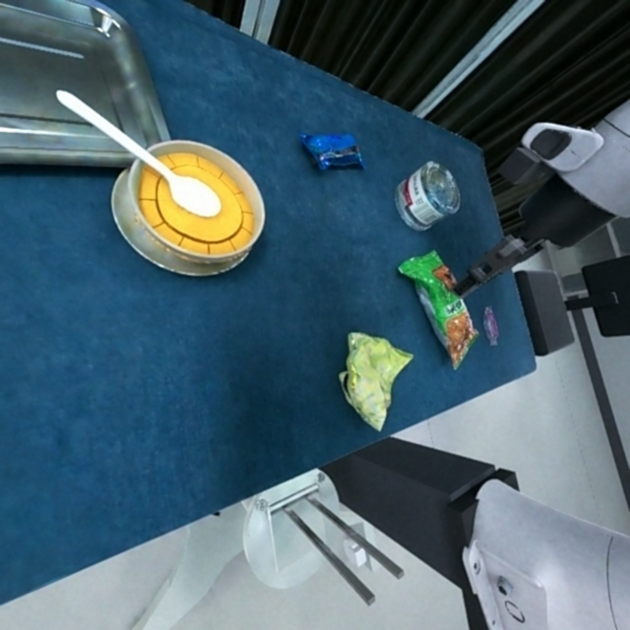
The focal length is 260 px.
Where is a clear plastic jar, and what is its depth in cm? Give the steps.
Position in the image: (417, 202)
Edge pixels: (403, 208), (454, 180)
Apparent span = sqrt((454 - 403)^2 + (208 - 180)^2) = 58 px
Actual span: about 10.9 cm
Distance from the camera = focal length * actual span / apparent span = 260 * 10.9 / 58 = 48.9 cm
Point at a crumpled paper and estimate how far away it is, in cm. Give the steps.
Position in the image: (371, 366)
Edge pixels: (354, 406), (383, 338)
Apparent span = sqrt((383 - 354)^2 + (406 - 338)^2) = 74 px
Actual span: about 9.8 cm
Distance from the camera = focal length * actual span / apparent span = 260 * 9.8 / 74 = 34.4 cm
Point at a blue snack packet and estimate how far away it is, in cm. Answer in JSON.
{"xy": [324, 149], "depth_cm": 37.8}
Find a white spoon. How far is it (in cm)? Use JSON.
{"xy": [198, 196], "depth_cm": 25.5}
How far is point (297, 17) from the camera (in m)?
0.473
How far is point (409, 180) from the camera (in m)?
0.462
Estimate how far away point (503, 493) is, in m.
0.409
